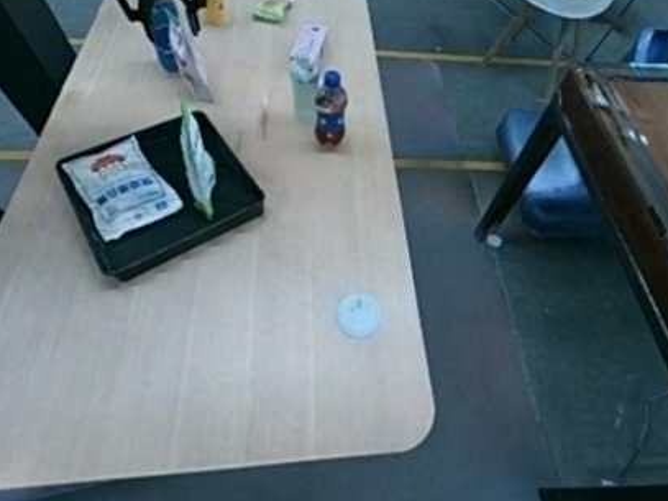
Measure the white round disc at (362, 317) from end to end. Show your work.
True size ≈ 7.6 cm
Opposite edges: (334, 317), (382, 317)
Size in pixels = 382 - 334 = 48 px
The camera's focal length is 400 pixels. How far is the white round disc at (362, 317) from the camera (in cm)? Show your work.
Distance from the camera = focal length · true size / size in pixels = 400 · 7.6 / 48 = 63.3 cm
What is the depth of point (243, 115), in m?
0.86
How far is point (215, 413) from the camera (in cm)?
55.2
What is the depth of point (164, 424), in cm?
53.9
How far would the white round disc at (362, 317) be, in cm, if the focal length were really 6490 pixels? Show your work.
Distance from the camera = focal length · true size / size in pixels = 6490 · 7.6 / 48 = 1027.6 cm
